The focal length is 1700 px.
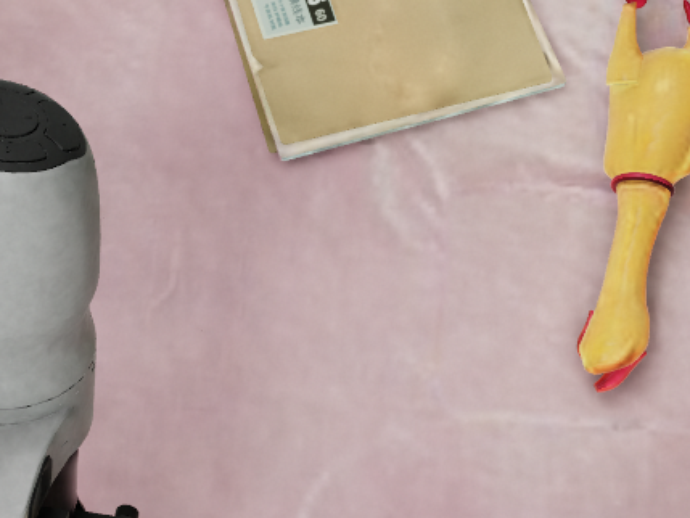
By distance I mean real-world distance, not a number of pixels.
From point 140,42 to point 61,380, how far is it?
0.520 metres

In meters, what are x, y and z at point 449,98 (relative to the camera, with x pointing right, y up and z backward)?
(0.075, 0.115, -1.225)

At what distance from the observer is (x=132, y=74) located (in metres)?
1.226

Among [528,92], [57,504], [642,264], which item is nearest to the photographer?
[57,504]

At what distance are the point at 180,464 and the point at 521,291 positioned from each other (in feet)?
0.860

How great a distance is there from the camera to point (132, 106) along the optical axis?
1.216 metres

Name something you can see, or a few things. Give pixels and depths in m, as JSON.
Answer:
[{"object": "brown spiral notebook", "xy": [312, 92], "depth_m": 1.221}, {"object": "yellow rubber chicken", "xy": [642, 90], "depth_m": 1.193}]

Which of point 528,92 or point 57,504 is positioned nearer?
point 57,504

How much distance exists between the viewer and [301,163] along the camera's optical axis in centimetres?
120.7

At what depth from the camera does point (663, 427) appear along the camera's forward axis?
1150 millimetres

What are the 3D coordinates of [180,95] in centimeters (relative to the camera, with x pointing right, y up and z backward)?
(-11.9, 11.8, -122.2)

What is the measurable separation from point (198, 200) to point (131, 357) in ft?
0.408

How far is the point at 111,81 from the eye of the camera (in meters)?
1.223

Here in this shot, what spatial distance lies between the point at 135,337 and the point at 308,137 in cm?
18.9

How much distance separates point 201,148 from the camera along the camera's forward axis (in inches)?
47.52

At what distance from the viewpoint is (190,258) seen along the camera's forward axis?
117.5cm

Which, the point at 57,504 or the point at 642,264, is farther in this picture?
the point at 642,264

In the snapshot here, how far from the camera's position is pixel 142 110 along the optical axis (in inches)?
47.87
